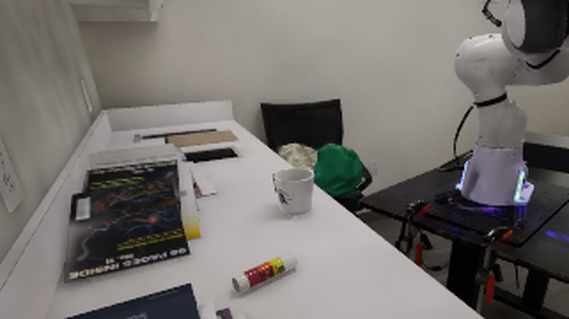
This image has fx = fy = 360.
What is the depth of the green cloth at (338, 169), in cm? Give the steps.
Physical size ≈ 23.7 cm
Endpoints: (338, 145), (338, 194)
Size in the image = 194 − 145 = 49 px
Depth = focal length × physical size ÷ size in the image = 360 × 23.7 ÷ 49 = 174.1 cm
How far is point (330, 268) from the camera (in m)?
0.642
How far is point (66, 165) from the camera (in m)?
0.888
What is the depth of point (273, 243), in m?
0.726
